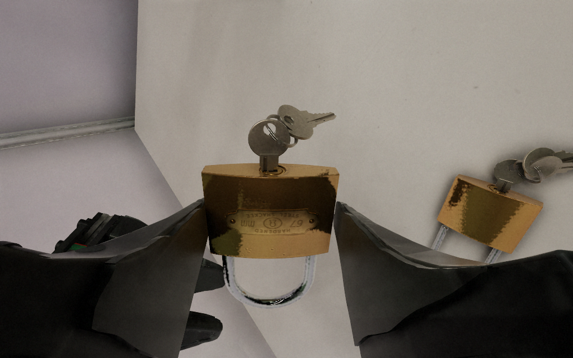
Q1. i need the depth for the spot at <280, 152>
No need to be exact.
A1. 12 cm.

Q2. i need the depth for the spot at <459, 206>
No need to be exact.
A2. 21 cm.

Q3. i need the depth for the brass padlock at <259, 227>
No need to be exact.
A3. 13 cm.

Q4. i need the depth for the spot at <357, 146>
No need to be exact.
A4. 28 cm.

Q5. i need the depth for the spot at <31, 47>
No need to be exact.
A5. 52 cm.

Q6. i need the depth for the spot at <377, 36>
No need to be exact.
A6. 23 cm.

